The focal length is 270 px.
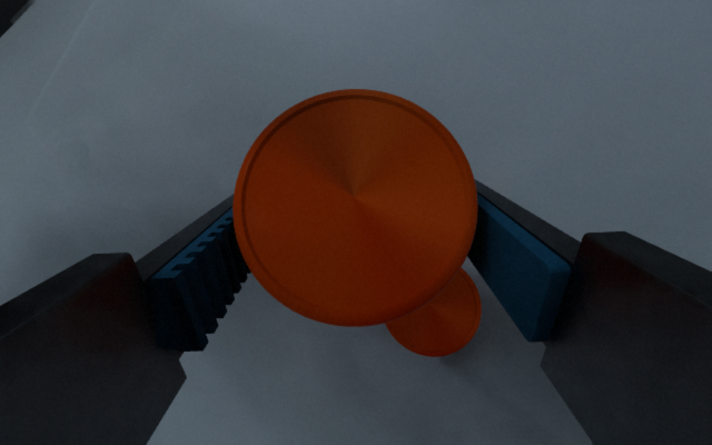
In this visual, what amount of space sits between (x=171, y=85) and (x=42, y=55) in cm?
30.4

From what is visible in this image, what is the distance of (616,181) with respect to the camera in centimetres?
21.3

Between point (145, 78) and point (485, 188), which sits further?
point (145, 78)

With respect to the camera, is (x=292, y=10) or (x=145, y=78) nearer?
(x=292, y=10)

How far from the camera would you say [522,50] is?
0.852 ft

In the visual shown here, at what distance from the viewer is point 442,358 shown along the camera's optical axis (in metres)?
0.209

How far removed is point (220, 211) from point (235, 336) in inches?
8.97

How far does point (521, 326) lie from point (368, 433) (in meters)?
0.215

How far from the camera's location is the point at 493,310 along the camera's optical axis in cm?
21.0

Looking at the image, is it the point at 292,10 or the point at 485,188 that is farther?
the point at 292,10

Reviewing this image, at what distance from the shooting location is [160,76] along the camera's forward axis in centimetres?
36.8

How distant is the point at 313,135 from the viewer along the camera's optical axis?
0.062m

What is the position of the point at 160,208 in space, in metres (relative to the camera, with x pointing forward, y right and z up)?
(0.310, -0.223, 0.016)

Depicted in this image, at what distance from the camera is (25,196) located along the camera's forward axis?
0.368 metres

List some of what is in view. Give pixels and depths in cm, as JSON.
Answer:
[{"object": "orange cup", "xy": [368, 176], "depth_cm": 6.0}]

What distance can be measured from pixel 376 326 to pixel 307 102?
0.201 meters

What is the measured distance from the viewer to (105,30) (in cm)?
42.6

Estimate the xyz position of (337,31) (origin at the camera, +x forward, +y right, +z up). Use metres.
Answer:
(0.318, -0.022, 0.223)
